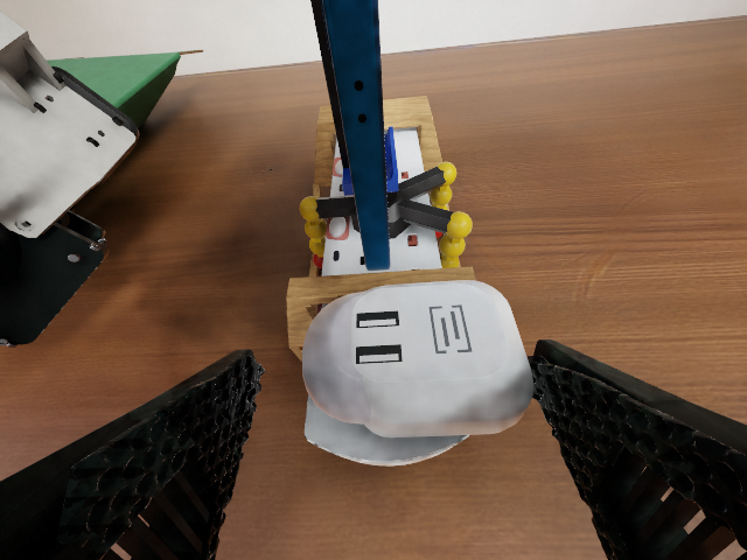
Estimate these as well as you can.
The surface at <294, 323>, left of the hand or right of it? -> Left
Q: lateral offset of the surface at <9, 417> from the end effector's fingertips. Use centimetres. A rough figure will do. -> 23 cm left
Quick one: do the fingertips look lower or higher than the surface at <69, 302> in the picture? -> Lower
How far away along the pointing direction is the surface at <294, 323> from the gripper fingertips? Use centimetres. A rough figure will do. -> 4 cm
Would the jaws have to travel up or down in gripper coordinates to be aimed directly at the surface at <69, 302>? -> Down
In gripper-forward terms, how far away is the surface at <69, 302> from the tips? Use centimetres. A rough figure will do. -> 12 cm
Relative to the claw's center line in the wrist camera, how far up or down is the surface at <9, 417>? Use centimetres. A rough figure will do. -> 9 cm down
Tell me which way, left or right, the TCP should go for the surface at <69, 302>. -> Left
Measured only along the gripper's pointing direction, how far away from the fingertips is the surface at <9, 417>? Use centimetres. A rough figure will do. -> 4 cm
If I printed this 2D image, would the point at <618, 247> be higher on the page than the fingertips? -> Yes
